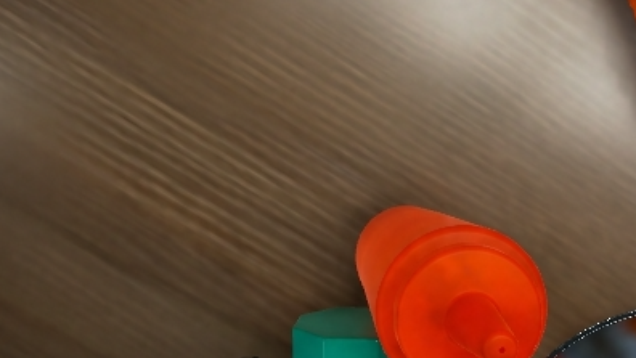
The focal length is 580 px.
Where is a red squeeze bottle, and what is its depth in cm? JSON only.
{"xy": [434, 302], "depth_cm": 10.7}
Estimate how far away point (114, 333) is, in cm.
20.3
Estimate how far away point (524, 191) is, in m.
0.199
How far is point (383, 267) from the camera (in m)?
0.119
